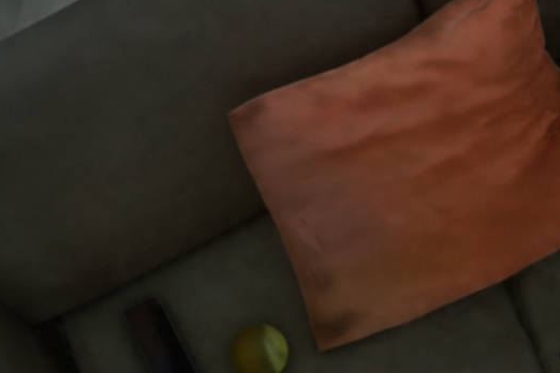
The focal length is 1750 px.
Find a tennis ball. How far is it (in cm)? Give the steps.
Pixel: (254, 361)
Opposite edges: (229, 352), (287, 352)
Size in the image = 287 - 229 = 58 px
Physical size ~ 6.4 cm
Distance = focal length * physical size / size in the image = 1750 * 6.4 / 58 = 193.1 cm
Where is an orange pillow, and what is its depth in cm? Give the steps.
Pixel: (451, 164)
Opposite edges: (373, 52), (491, 285)
Size in the image = sqrt((491 - 373)**2 + (285 - 52)**2) = 261 px
Physical size ~ 29.4 cm
Distance = focal length * physical size / size in the image = 1750 * 29.4 / 261 = 197.1 cm
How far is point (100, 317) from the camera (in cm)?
203.1
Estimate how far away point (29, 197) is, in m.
1.84
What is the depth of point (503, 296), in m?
2.03
